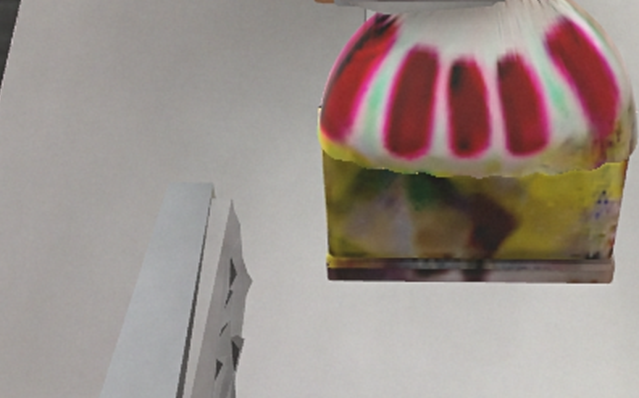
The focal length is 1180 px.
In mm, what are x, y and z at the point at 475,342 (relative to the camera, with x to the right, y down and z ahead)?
(44, 41, 335)

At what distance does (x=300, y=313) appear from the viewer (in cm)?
34.2

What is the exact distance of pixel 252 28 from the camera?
0.392 metres

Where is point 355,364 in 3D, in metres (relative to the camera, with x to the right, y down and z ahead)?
(0.010, 0.047, 0.334)

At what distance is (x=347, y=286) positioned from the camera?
346 mm

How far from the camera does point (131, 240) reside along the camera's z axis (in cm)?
35.7

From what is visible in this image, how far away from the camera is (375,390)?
0.330 m

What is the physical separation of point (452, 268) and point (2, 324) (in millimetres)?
233

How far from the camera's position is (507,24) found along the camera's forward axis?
0.115m

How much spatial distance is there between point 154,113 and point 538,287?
0.133 m

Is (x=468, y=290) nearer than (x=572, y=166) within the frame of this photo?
No

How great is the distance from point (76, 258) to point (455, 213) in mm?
236

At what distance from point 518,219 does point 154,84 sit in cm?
26.1

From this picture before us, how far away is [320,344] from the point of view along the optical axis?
338mm

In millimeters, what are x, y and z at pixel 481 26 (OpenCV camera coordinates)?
(16, -17, 115)

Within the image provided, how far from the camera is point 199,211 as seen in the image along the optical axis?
4.50 inches

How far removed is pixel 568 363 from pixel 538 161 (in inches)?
8.65

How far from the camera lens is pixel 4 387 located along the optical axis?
0.338 m
